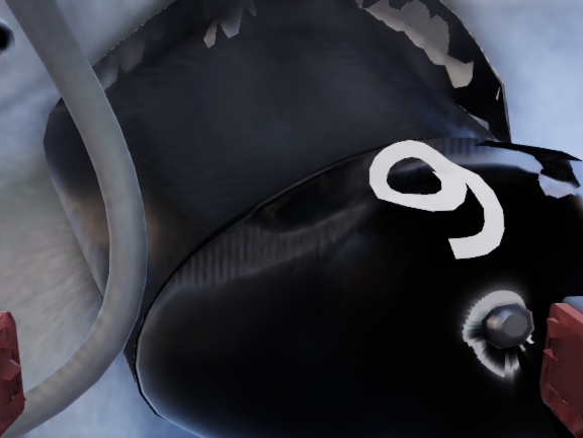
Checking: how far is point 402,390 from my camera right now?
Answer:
112 millimeters
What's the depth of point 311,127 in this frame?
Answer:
222 millimeters
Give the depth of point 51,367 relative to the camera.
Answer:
248 millimeters
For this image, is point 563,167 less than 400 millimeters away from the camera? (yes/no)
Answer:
yes
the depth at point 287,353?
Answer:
125 millimeters
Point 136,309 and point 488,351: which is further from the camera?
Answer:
point 136,309
